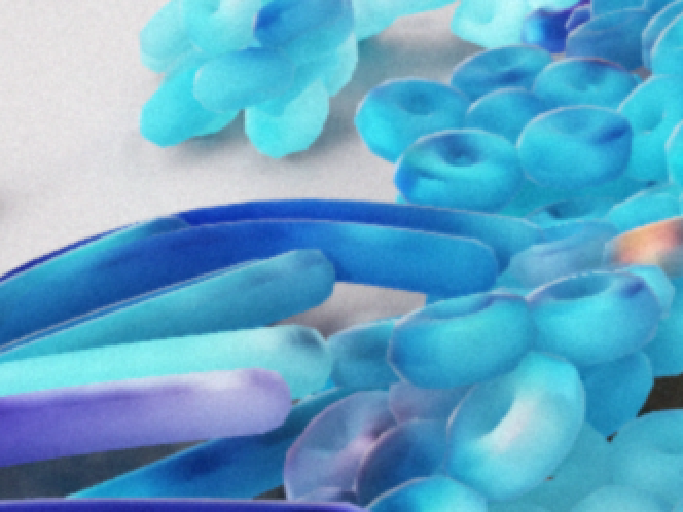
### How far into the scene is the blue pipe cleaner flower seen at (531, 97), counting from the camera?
18.9 centimetres

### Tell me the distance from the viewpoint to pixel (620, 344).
13.7 centimetres

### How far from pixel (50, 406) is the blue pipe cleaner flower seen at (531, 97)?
7.8 centimetres

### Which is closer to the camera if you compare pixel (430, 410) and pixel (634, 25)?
Pixel (430, 410)

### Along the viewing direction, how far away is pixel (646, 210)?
17.1 centimetres

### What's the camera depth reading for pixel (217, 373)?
14.2 centimetres

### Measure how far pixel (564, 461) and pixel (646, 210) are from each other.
3.6 centimetres

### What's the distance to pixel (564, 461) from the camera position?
14.8 centimetres

